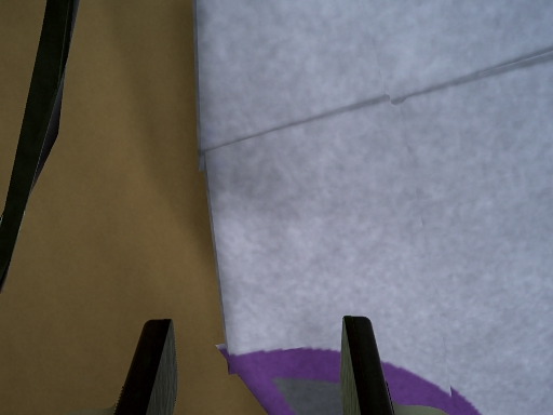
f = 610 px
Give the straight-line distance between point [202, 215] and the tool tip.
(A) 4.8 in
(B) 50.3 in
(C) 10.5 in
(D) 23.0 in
(A)
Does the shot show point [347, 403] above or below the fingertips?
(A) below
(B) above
(A)
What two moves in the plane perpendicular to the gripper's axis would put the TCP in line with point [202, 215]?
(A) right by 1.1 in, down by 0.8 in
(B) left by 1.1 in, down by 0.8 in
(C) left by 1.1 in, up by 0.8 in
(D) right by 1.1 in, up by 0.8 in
(B)
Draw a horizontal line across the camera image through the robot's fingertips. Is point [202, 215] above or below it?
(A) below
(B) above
(B)
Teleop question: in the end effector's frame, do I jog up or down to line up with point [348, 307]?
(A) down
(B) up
(A)
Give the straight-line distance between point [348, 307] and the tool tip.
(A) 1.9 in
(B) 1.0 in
(A)
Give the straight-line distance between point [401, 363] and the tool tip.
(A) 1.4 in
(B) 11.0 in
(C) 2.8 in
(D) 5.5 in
(C)
